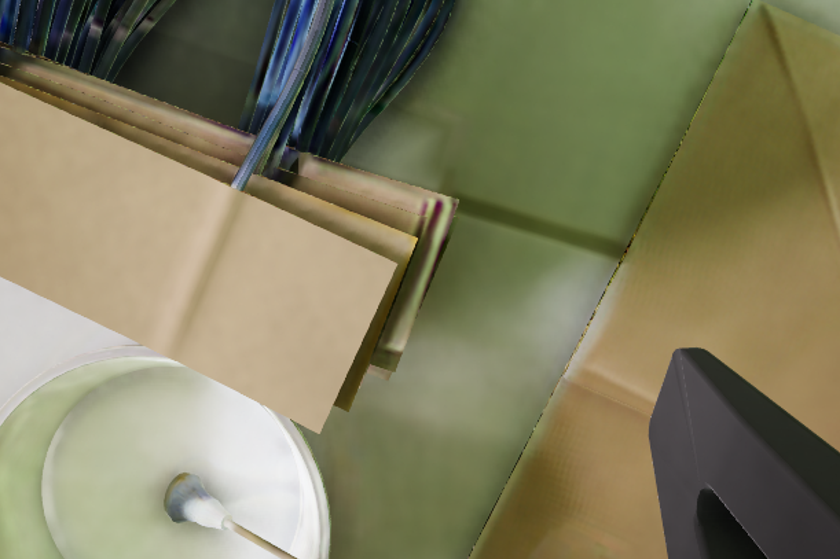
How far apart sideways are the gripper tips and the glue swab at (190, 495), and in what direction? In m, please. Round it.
Left 0.03 m.
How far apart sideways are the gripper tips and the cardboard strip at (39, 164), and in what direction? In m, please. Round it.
Left 0.06 m.
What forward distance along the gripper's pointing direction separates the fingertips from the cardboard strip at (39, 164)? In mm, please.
~130 mm.
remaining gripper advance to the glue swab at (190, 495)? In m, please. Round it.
~0.12 m.
